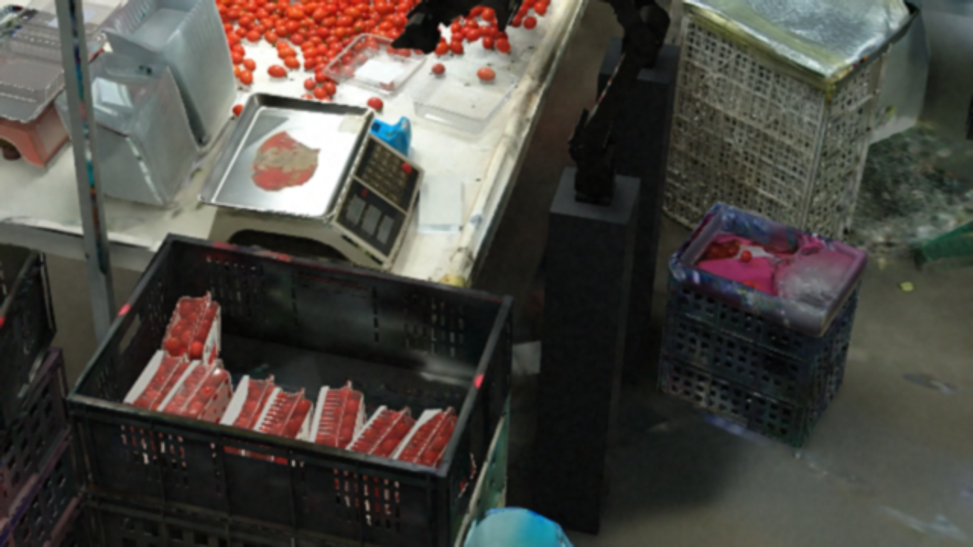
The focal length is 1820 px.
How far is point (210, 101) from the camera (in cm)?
324.9
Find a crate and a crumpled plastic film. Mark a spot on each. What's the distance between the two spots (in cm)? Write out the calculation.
Crate: pixel (713, 336), depth ≈ 386.6 cm
Crumpled plastic film: pixel (812, 286), depth ≈ 375.0 cm
Difference in the image plane ≈ 21.8 cm
Depth difference = 386.6 - 375.0 = 11.6 cm
Total distance = √(difference in the image plane² + depth difference²) = √(21.8² + 11.6²) = 24.7 cm
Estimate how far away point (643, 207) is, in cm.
372.8
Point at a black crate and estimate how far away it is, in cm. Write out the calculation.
Pixel: (292, 493)
Opposite edges: (91, 358), (495, 433)
Size in the image = √((495 - 91)² + (433 - 358)²) = 411 px
Actual size ≈ 64.5 cm
Distance = focal length × actual size / size in the image = 1820 × 64.5 / 411 = 285.6 cm
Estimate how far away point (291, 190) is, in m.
3.03
